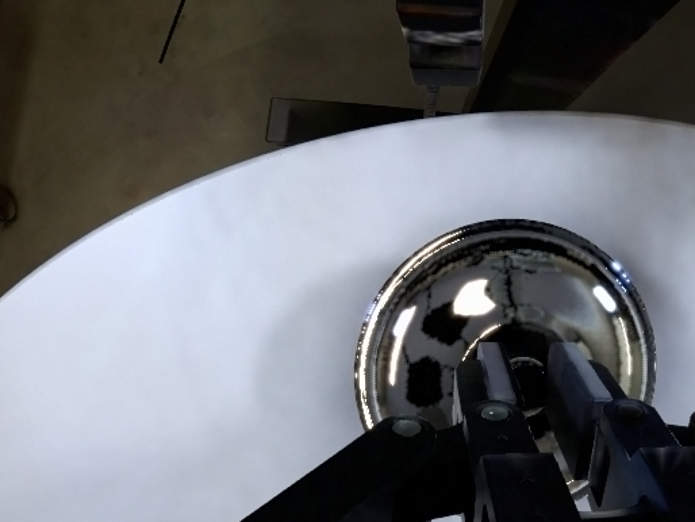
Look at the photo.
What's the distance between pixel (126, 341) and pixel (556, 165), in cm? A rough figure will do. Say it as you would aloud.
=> eighteen centimetres
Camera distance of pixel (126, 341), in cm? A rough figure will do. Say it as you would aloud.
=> twenty-three centimetres
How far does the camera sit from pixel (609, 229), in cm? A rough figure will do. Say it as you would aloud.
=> twenty-one centimetres
